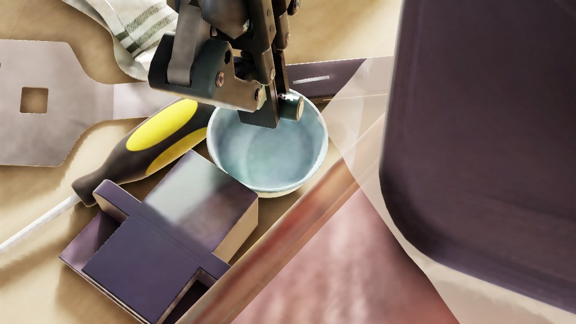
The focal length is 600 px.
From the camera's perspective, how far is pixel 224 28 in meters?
0.24

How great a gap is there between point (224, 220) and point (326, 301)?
0.444 feet

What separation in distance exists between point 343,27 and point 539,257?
0.934 ft

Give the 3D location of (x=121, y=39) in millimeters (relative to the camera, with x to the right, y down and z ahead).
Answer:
(-111, -81, 397)

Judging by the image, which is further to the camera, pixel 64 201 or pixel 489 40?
pixel 64 201

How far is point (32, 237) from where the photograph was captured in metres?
0.35

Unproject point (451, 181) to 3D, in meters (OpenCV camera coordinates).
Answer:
(0.050, 0.006, 0.183)

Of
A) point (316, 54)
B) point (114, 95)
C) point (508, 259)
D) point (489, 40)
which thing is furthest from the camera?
point (316, 54)

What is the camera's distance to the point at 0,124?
0.36m

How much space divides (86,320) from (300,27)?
0.24 meters

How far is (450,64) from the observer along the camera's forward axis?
0.659 ft

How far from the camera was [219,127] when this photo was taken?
1.186 feet

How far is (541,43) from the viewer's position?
20.7cm

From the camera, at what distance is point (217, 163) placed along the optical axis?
1.107 feet

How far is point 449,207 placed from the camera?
180 millimetres

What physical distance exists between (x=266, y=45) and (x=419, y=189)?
10.9 centimetres

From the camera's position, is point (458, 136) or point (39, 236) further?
point (39, 236)
